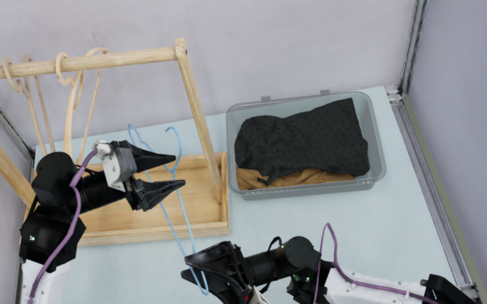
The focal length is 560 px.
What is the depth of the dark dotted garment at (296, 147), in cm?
157.1
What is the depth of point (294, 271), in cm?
100.3
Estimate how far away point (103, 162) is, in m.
0.862
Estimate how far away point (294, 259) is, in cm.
97.7
